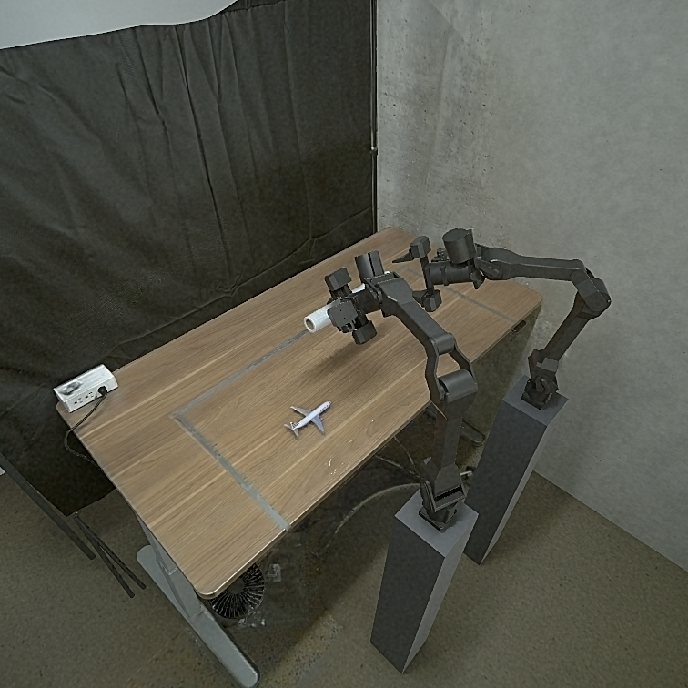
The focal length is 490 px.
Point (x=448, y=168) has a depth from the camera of 183 centimetres.
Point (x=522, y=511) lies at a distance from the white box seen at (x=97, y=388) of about 174 centimetres.
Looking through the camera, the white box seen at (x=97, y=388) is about 134 centimetres away.
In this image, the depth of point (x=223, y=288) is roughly 160 centimetres.
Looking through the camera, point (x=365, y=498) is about 212 centimetres away.
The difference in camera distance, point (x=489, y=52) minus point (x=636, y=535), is -47 centimetres.
